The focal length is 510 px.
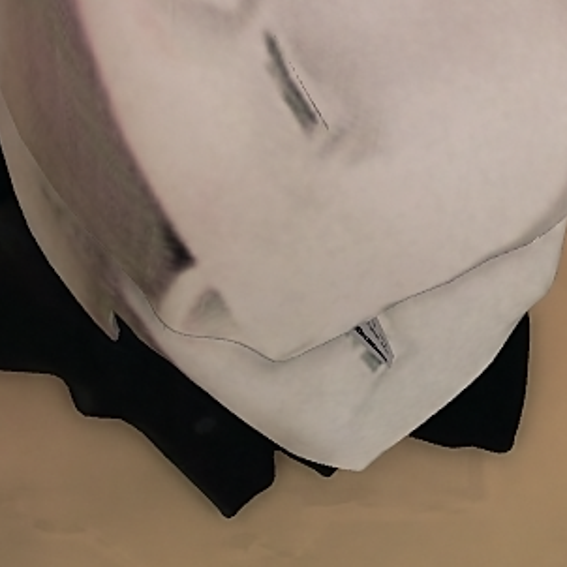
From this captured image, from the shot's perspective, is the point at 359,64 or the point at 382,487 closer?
the point at 359,64

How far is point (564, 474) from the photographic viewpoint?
0.269 metres

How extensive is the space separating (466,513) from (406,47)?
22.7 centimetres

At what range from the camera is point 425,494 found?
0.264 m

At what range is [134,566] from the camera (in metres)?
0.253

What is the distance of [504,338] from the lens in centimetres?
21.0

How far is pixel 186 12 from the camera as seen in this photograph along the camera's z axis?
0.436ft

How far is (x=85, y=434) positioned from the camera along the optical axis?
9.94 inches

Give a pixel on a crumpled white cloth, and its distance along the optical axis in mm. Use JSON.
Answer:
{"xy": [365, 117], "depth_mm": 149}

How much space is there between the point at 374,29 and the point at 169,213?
0.077 m

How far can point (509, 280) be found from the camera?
0.187 meters

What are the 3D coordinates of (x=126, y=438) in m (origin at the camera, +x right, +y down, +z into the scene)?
(-0.083, 0.082, 0.254)

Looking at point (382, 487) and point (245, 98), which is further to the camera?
point (382, 487)

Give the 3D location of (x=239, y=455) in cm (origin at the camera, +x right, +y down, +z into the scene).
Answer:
(-2.3, 8.6, 24.3)

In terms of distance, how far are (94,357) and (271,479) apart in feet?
0.357

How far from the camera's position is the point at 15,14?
0.141m

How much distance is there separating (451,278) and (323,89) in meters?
0.071
